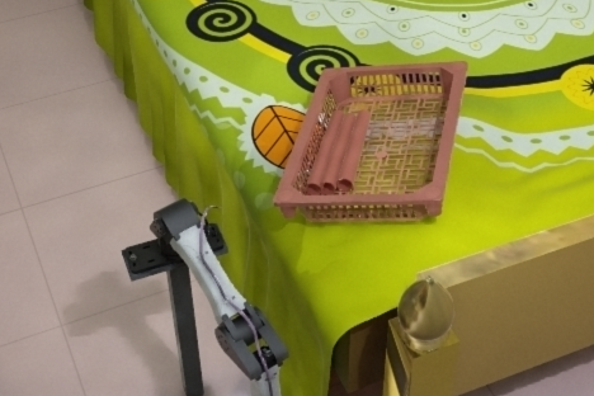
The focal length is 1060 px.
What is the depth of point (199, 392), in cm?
255.2
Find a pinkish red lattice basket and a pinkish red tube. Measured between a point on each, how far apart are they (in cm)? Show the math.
Pinkish red lattice basket: at (455, 85), depth ≈ 241.3 cm
Pinkish red tube: at (334, 174), depth ≈ 229.7 cm
Offset in the image plane ≈ 33.9 cm
Depth offset = 241.3 - 229.7 = 11.6 cm
Straight-line distance = √(offset in the image plane² + depth offset²) = √(33.9² + 11.6²) = 35.8 cm
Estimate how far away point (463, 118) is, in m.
2.457
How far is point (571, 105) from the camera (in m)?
2.596
